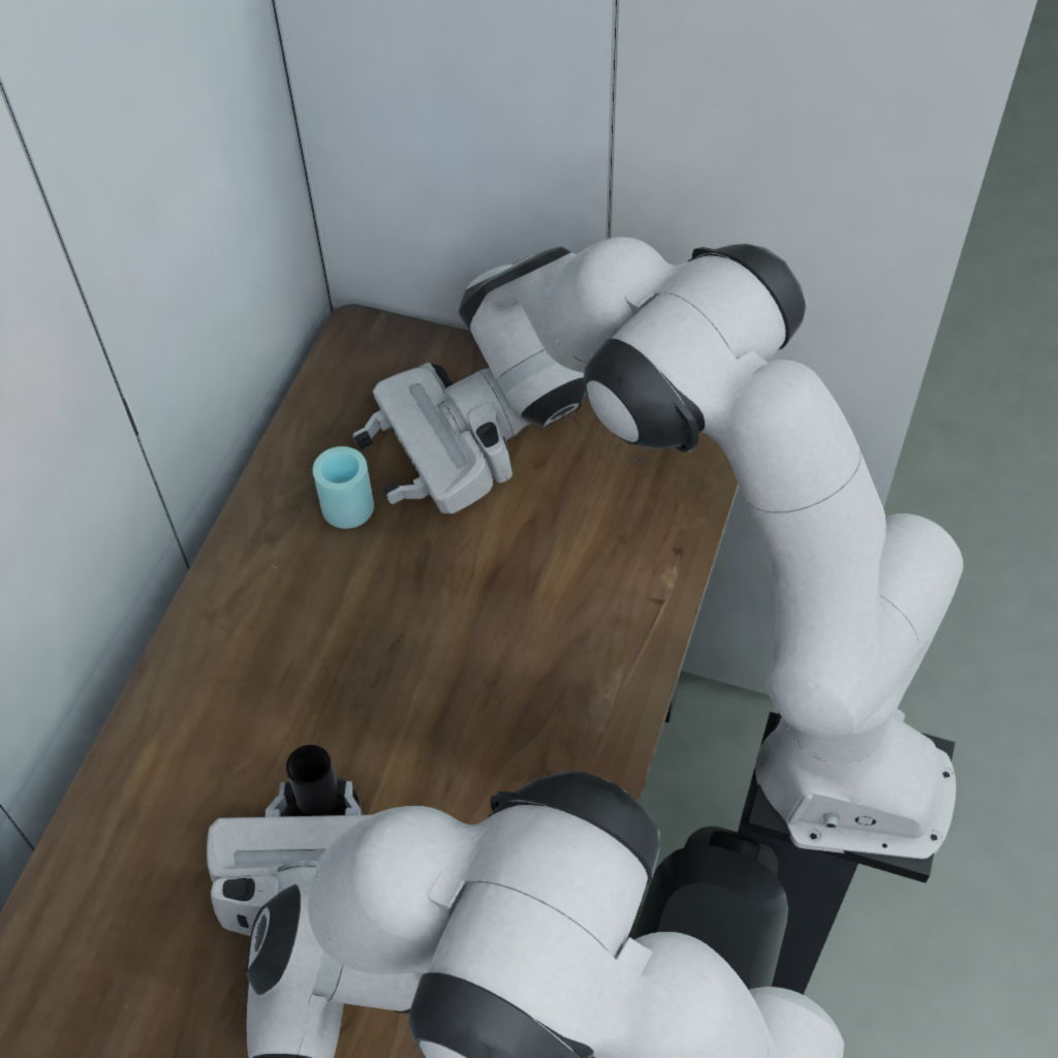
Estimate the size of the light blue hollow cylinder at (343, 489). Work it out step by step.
Physical size ≈ 10.0 cm
Edge pixels: (335, 447), (351, 527)
Apparent size = √((351 − 335)² + (527 − 447)²) = 82 px
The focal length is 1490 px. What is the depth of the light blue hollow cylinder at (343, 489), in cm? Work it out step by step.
Depth = focal length × physical size / apparent size = 1490 × 10.0 / 82 = 181.7 cm
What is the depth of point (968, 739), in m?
2.440
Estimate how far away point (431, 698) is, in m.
1.656
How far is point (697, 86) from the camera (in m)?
1.545
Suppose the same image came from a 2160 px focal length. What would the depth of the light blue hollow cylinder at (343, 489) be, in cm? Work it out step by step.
Depth = focal length × physical size / apparent size = 2160 × 10.0 / 82 = 263.4 cm
